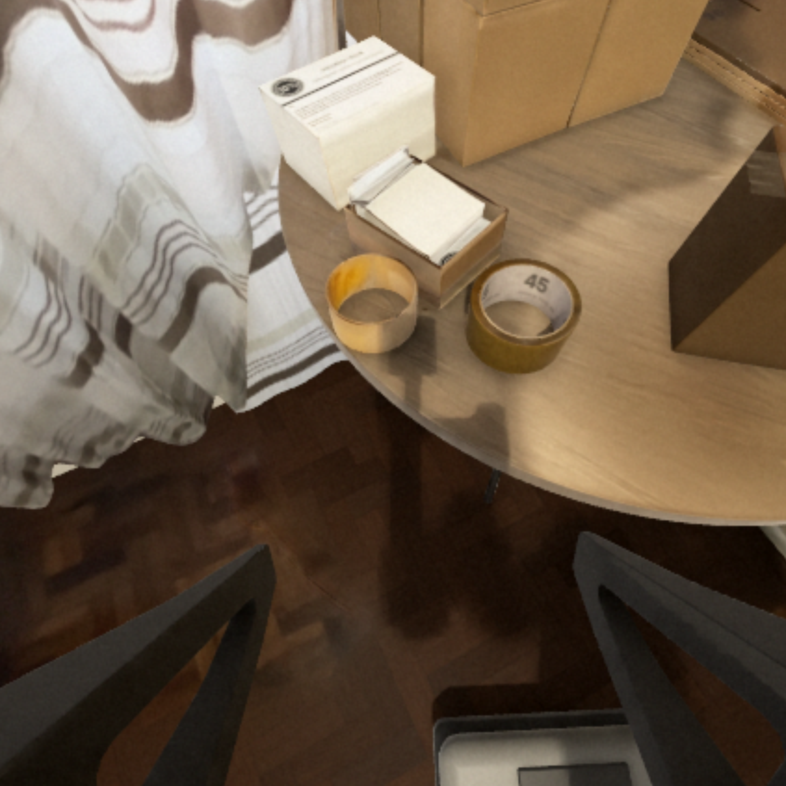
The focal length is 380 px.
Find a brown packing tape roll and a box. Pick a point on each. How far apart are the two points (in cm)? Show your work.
Brown packing tape roll: at (498, 353), depth: about 32.9 cm
Box: at (668, 17), depth: about 41.4 cm
Offset in the image plane: about 43.1 cm
Depth offset = 41.4 - 32.9 = 8.5 cm
Distance = sqrt(offset in the image plane^2 + depth offset^2) = sqrt(43.1^2 + 8.5^2) = 43.9 cm
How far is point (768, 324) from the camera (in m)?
0.30
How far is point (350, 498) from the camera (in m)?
1.08
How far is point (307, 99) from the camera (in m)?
0.38
